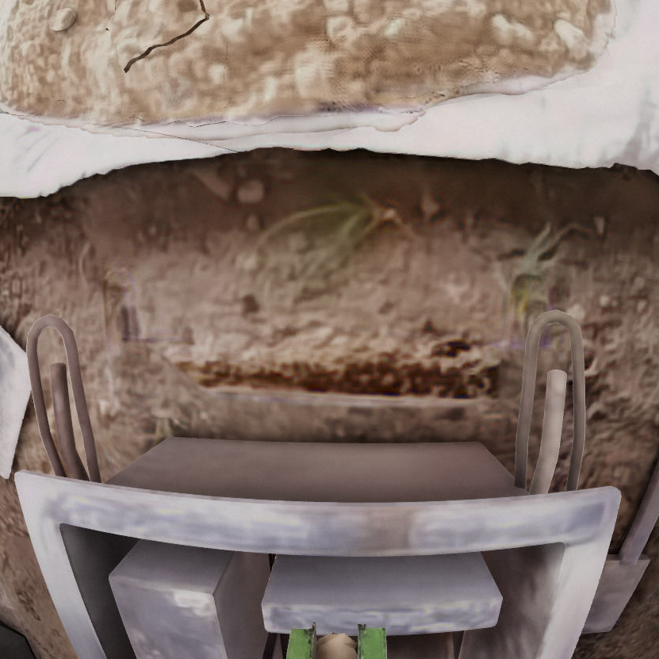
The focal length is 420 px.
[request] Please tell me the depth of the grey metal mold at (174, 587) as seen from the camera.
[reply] 13 centimetres
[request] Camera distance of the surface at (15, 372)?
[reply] 26 centimetres
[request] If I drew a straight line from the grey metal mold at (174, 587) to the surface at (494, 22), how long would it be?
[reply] 32 centimetres
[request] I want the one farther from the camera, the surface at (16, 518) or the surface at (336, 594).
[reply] the surface at (16, 518)
